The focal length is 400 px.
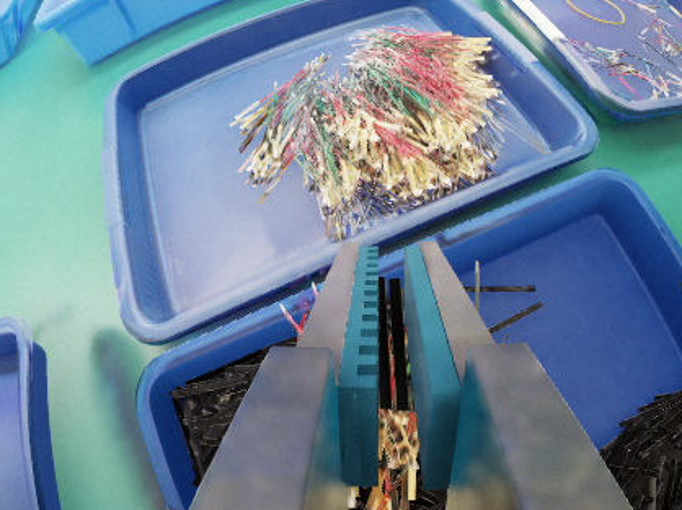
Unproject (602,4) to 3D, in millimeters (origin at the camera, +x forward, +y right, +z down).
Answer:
(228, 200, -204)

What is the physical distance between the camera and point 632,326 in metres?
0.135

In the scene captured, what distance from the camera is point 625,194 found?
0.457 ft

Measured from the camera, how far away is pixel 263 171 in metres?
0.181

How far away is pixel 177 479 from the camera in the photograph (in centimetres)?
11.3

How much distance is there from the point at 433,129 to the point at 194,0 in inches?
8.88

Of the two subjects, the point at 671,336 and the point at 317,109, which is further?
the point at 317,109

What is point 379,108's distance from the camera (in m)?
0.163

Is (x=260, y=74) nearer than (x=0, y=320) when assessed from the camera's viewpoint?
No

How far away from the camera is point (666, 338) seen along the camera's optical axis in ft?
0.427

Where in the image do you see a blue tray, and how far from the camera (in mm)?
(2,390), 155 mm

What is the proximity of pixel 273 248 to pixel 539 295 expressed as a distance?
110 millimetres

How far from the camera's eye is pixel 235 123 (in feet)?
0.654

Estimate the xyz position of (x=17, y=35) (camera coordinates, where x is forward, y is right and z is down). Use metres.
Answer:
(0.317, -0.384, -0.256)

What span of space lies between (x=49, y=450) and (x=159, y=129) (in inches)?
6.94

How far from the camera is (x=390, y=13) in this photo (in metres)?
0.225

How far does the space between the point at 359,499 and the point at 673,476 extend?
0.365 feet

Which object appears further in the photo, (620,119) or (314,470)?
(620,119)
